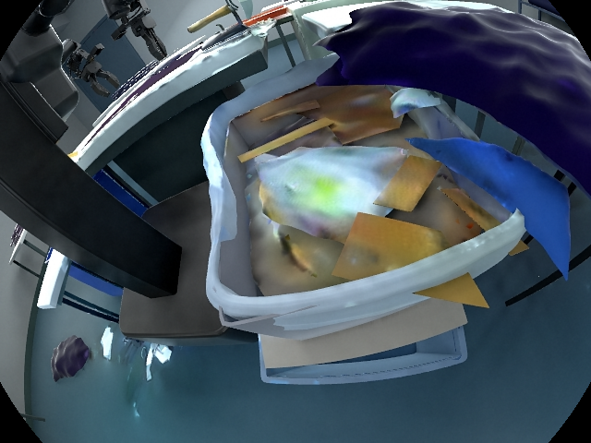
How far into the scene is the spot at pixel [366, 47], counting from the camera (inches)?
9.6in
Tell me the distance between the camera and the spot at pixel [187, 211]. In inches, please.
32.8in
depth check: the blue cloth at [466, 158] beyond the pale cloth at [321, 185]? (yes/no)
No
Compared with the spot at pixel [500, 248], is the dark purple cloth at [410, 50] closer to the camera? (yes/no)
No
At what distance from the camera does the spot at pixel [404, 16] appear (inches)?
8.5in
